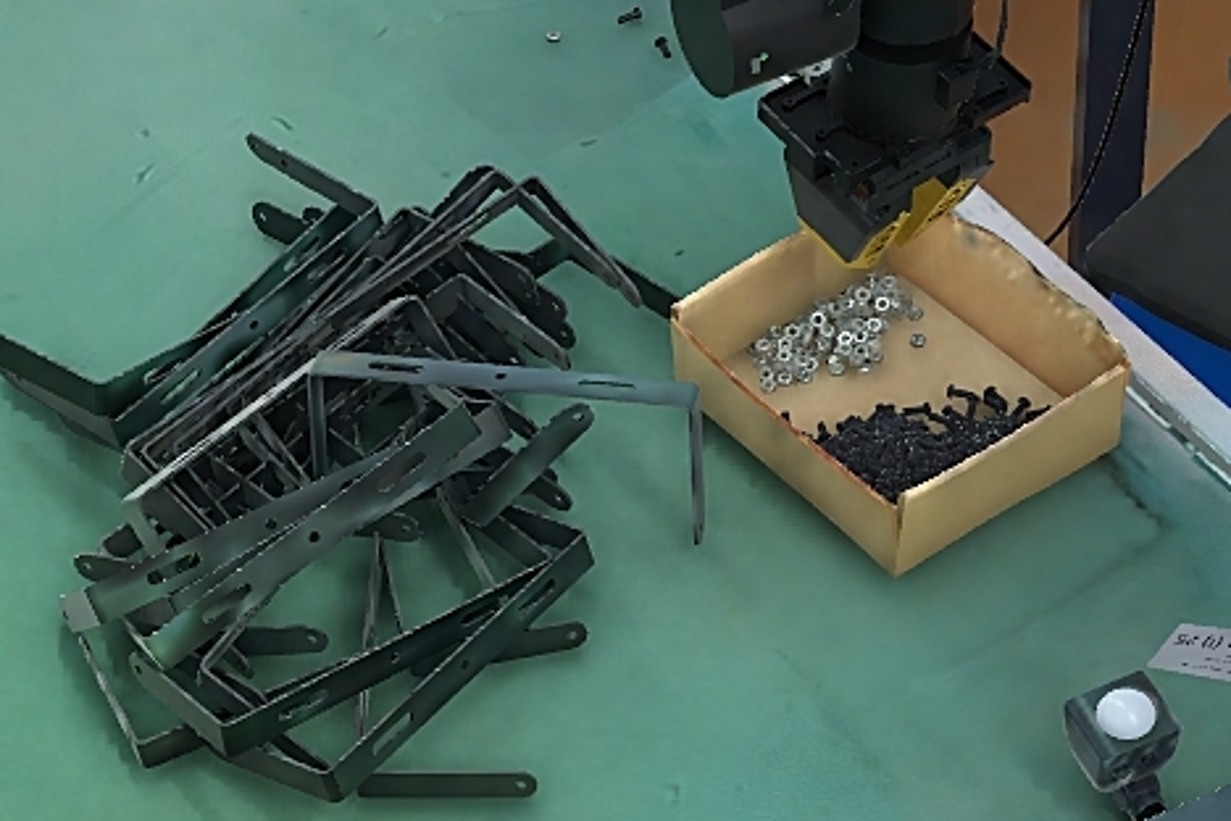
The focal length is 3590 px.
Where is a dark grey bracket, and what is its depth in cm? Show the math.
Location: (290, 546)
Edge pixels: (142, 644), (462, 402)
Size in pixels = √((462 − 142)² + (644 − 402)²) = 401 px
Actual size ≈ 17.6 cm
Depth = focal length × actual size / size in pixels = 3590 × 17.6 / 401 = 157.6 cm
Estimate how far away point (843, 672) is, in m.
1.567
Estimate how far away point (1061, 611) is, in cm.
157.2
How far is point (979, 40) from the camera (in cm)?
157.0
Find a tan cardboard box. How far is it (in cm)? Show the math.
Location: (990, 303)
Edge pixels: (757, 457), (1051, 281)
Size in pixels = √((1051 − 757)² + (457 − 281)²) = 343 px
Actual size ≈ 15.6 cm
Depth = focal length × actual size / size in pixels = 3590 × 15.6 / 343 = 163.3 cm
